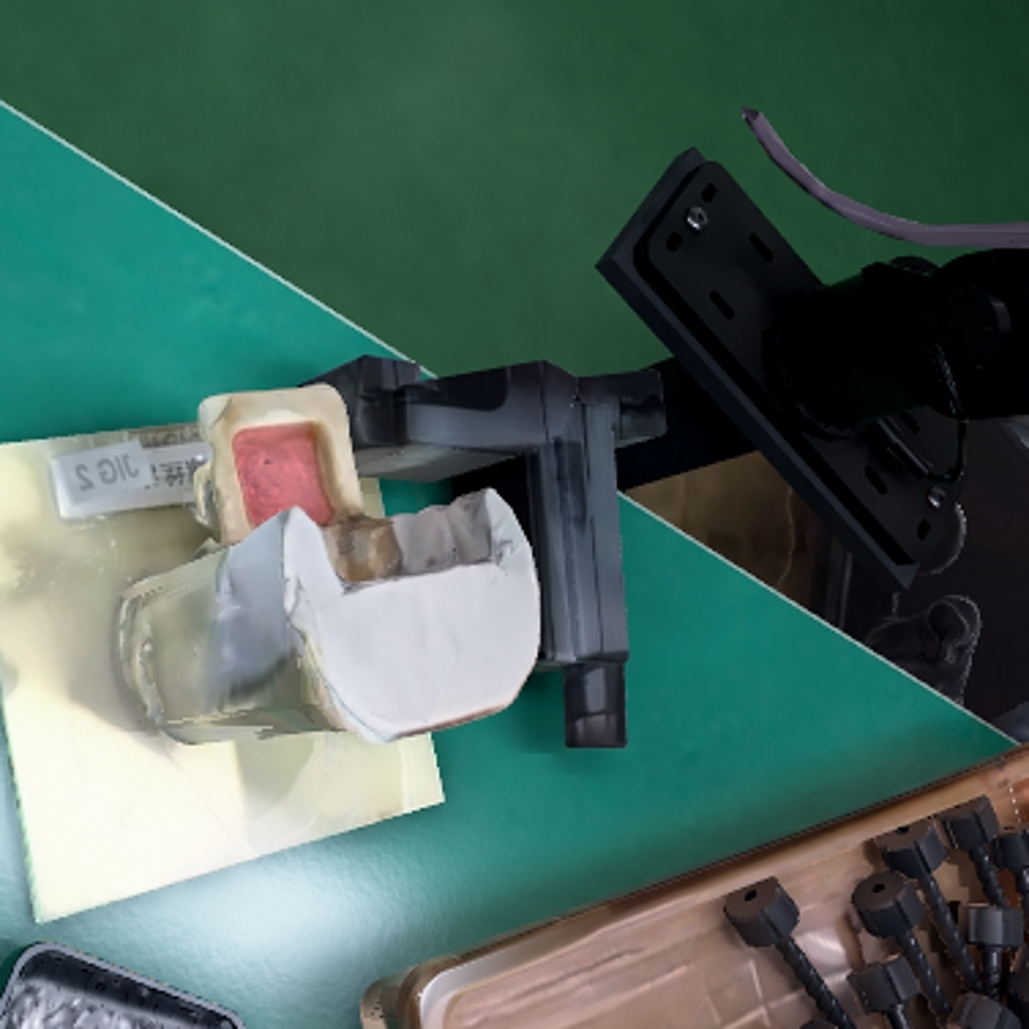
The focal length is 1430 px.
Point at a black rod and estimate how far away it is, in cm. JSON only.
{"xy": [882, 899], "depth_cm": 58.9}
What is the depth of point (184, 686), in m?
0.435
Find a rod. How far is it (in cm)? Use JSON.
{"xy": [880, 994], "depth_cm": 57.7}
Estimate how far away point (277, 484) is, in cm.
43.6
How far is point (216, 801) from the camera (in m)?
0.471
